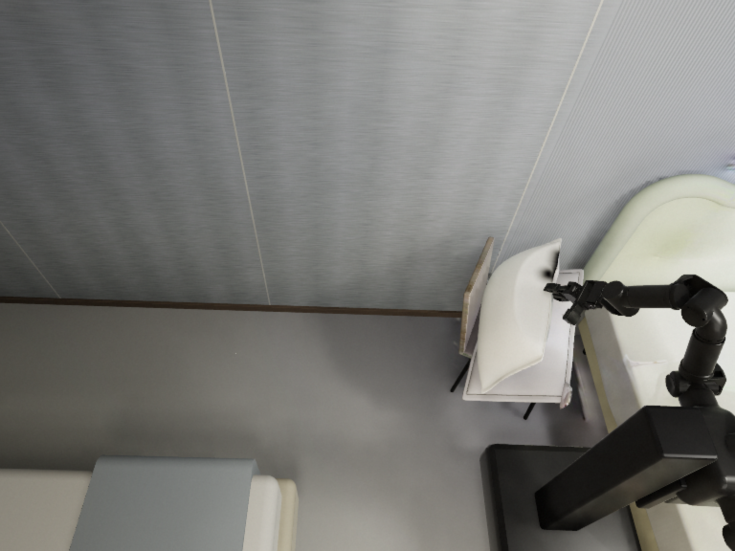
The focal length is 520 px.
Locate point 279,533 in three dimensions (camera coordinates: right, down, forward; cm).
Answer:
(-35.0, 103.4, 206.7)

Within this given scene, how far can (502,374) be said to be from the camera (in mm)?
2081

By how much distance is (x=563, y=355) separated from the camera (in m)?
2.195

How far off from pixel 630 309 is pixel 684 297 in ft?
0.609

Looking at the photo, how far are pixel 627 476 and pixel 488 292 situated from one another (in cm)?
93.0

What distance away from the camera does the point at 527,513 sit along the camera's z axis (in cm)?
219.9

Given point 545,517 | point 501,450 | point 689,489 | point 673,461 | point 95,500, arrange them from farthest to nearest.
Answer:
1. point 501,450
2. point 545,517
3. point 95,500
4. point 689,489
5. point 673,461

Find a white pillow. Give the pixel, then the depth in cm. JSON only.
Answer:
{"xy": [523, 303], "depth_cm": 206.6}

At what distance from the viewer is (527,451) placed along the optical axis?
235.6cm

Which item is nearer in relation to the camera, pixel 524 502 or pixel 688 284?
pixel 688 284

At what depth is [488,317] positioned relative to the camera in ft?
7.130

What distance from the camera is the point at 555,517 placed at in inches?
79.65

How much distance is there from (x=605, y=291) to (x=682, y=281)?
0.754 ft

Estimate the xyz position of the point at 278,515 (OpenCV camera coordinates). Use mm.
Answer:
(-346, 938, 2018)

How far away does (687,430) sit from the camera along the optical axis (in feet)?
4.713

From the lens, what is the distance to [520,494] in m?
2.243

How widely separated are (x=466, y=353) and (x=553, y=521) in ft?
2.473

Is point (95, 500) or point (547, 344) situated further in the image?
point (547, 344)
